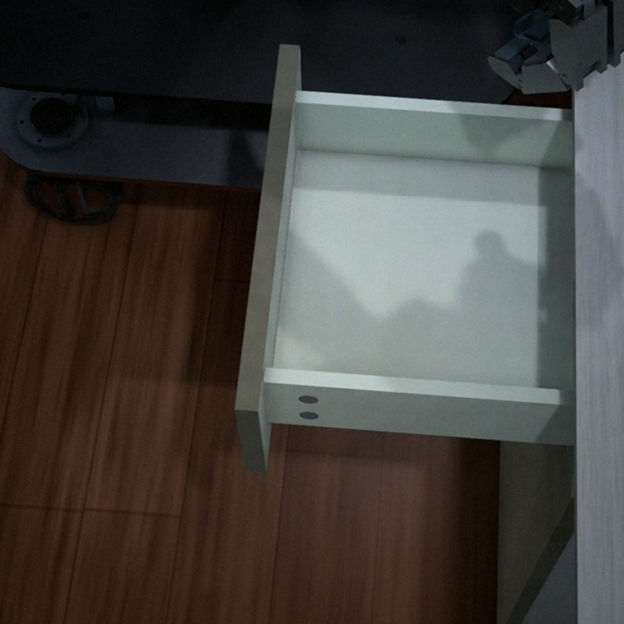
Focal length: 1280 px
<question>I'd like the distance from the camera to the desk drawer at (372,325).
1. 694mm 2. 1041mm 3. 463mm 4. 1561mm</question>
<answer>2</answer>
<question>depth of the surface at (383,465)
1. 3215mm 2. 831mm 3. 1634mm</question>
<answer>3</answer>
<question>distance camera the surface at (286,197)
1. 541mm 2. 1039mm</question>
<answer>2</answer>
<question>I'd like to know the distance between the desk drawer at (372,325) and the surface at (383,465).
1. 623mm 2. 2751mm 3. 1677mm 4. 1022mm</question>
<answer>1</answer>
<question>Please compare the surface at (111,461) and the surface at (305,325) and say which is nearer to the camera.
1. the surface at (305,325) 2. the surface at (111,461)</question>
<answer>1</answer>
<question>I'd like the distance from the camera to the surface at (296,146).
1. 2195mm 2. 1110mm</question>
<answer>2</answer>
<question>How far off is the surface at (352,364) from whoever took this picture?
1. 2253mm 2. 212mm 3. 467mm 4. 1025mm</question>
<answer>4</answer>
